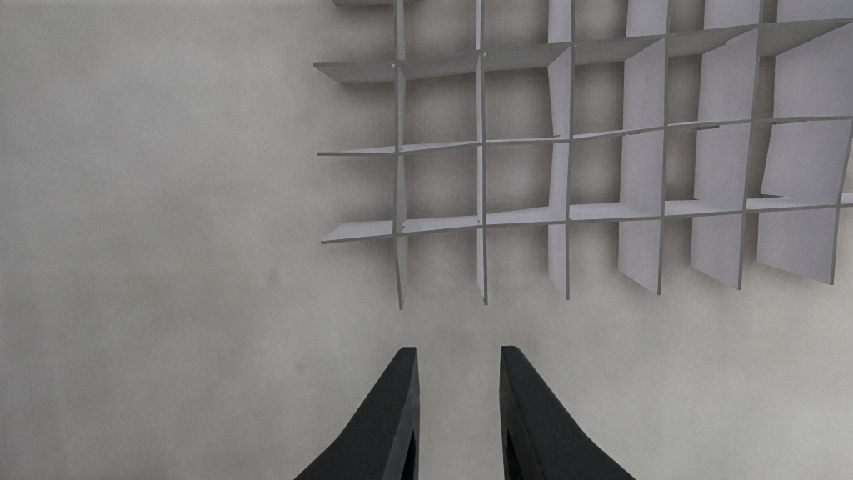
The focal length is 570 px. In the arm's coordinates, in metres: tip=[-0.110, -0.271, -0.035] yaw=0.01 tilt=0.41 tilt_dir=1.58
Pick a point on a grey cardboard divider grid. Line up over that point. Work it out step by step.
Grey cardboard divider grid: at (727, 101)
Going straight down, the gripper lands at: (456, 300)
Gap right in the image ~ 0.066 m
Gap up in the image ~ 0.052 m
Image right, in the arm's axes = (cos(yaw), sin(yaw)) = (cos(0.01), sin(0.01)) = (1.000, 0.010)
Image up, in the arm's axes = (-sin(yaw), cos(yaw)) = (-0.010, 1.000)
Move = gap right * image right + gap up * image up = 0.066 * (1.000, 0.010) + 0.052 * (-0.010, 1.000) = (0.065, 0.053) m
Target = tip + move = (-0.110, -0.271) + (0.065, 0.053) = (-0.045, -0.218) m
Length of the move = sqrt(0.065**2 + 0.053**2) = 0.084 m
Lined up already (within 0.02 m)? 0.084 >= 0.02, so no
